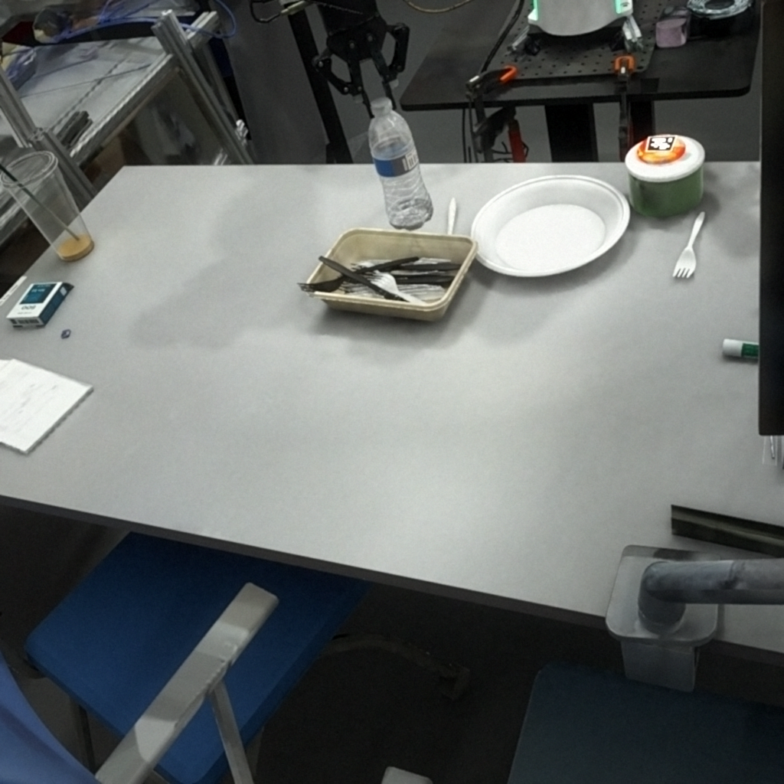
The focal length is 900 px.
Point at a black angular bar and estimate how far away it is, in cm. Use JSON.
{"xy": [772, 544], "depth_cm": 84.2}
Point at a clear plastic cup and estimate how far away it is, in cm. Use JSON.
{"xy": [53, 198], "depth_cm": 146.7}
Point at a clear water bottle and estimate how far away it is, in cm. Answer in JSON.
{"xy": [401, 182], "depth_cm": 127.7}
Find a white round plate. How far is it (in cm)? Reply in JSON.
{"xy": [563, 241], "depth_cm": 125.9}
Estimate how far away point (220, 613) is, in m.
1.318
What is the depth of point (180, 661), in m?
1.277
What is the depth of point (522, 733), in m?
1.100
